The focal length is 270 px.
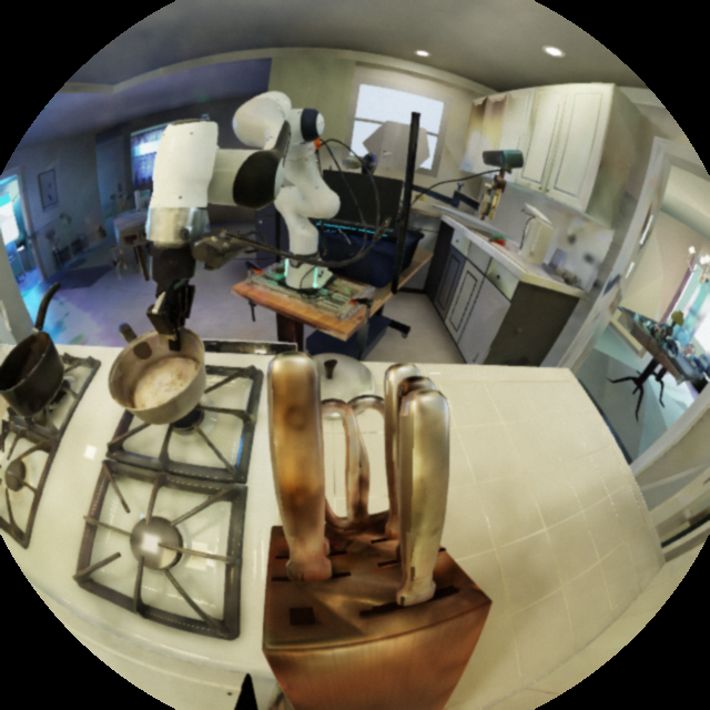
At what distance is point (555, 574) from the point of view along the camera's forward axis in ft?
0.790

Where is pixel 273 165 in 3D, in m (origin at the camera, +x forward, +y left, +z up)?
(0.321, 0.119, 0.276)

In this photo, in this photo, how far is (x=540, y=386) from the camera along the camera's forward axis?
56.6cm

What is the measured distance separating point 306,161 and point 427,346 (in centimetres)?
173.0

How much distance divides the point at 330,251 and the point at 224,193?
0.967 m

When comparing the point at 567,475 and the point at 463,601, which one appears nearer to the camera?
the point at 463,601

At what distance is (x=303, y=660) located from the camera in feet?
0.212

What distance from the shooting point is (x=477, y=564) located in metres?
0.271

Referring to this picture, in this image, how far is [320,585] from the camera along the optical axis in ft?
0.369

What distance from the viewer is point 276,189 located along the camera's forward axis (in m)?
0.352

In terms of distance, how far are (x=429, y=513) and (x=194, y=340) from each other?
15.99 inches

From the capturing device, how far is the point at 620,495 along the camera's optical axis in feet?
1.086

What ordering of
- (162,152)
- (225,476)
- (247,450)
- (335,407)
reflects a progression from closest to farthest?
(335,407) → (162,152) → (225,476) → (247,450)

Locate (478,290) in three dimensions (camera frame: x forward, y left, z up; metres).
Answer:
(1.746, -0.865, 0.454)

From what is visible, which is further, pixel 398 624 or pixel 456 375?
pixel 456 375

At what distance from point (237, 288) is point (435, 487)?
3.952 ft

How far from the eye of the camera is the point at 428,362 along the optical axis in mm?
2016

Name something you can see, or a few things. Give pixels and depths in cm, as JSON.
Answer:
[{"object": "knife", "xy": [294, 475], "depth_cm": 11.4}, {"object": "burner grate", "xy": [94, 367], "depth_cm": 41.9}, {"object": "scissors", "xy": [356, 470], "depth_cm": 17.3}, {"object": "pan", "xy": [146, 379], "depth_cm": 36.0}, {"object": "black pot", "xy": [49, 363], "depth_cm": 29.6}]
